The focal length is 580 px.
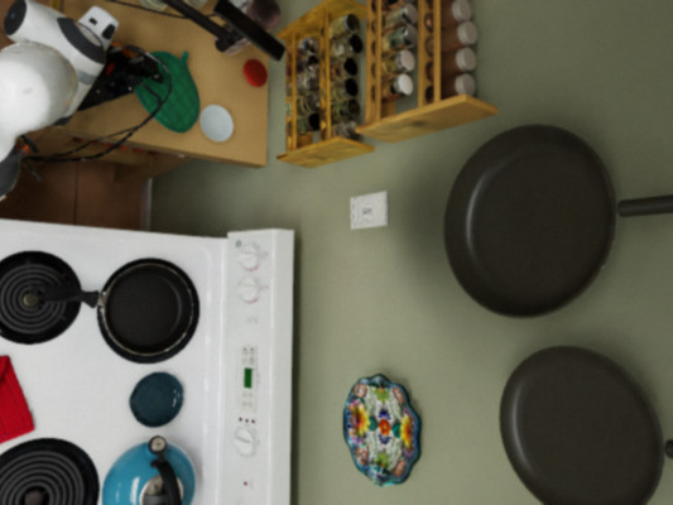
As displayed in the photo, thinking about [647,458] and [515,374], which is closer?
[647,458]

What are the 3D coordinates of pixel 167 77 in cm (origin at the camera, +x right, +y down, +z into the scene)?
(-40.1, -41.5, 137.3)

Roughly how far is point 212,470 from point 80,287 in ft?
1.798

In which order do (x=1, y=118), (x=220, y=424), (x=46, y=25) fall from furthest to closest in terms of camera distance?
(x=220, y=424), (x=46, y=25), (x=1, y=118)

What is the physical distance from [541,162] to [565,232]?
114 millimetres

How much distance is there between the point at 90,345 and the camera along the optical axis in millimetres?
1263

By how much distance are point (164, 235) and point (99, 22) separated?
1.599 feet

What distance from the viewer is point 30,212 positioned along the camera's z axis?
203.4 centimetres

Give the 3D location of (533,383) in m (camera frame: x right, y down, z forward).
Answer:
(0.287, 0.191, 0.862)

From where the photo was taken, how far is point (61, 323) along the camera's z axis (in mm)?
1235

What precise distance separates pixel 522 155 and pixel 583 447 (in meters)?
0.426

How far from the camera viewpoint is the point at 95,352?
1.268 m

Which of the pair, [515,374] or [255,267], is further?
[255,267]

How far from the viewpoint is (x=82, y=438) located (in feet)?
4.067

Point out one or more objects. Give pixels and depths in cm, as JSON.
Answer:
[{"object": "white disc", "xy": [222, 128], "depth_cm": 150.4}, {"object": "black frying pan", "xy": [152, 299], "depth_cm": 134.3}, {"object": "hanging pan", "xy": [534, 250], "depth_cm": 87.5}, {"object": "blue kettle", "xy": [123, 474], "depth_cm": 119.7}]

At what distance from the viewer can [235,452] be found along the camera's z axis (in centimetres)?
129.8

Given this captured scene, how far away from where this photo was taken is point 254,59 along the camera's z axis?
1573mm

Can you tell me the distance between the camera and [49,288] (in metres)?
1.146
